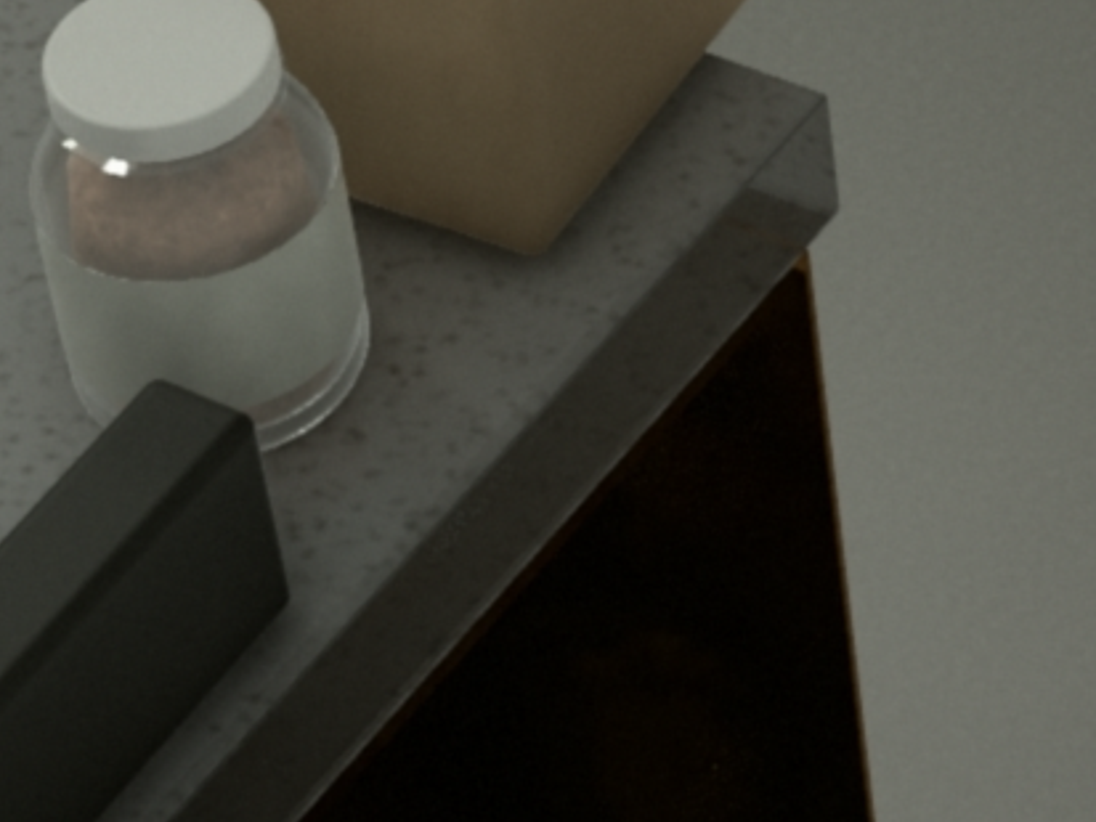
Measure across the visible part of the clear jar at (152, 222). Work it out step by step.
Physical span ~ 5.9 cm
Edge pixels: (40, 243), (344, 187)
Span in the image = sqrt((344 - 40)**2 + (243 - 187)**2) = 309 px
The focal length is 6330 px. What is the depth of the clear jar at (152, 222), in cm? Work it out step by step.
Distance = focal length * physical span / span in the image = 6330 * 5.9 / 309 = 120.9 cm
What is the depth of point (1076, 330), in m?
2.461
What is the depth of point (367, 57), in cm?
125.2
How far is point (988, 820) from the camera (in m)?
2.291
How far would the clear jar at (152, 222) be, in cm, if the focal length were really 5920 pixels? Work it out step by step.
Distance = focal length * physical span / span in the image = 5920 * 5.9 / 309 = 113.0 cm
